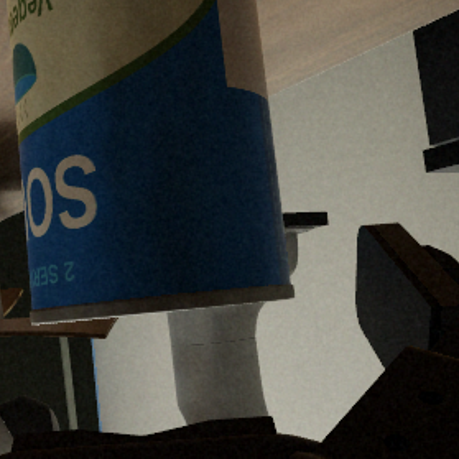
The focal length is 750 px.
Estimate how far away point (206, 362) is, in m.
0.911
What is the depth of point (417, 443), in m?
0.072
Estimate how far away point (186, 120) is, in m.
0.162
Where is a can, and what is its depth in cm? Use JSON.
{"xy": [181, 122], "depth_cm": 16.2}
